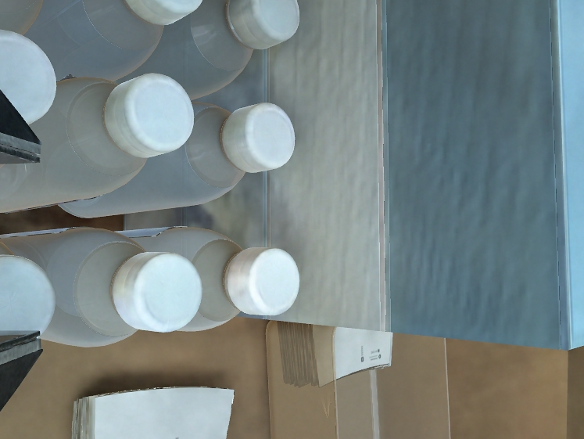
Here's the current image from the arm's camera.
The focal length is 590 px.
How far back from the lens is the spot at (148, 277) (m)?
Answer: approx. 0.228 metres
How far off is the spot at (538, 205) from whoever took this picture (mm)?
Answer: approx. 222 millimetres
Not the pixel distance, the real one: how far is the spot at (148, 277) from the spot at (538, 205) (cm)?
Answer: approx. 15.0 centimetres
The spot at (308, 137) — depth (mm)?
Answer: approx. 310 millimetres
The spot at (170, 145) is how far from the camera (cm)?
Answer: approx. 23.7 centimetres
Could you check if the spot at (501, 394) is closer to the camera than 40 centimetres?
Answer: no
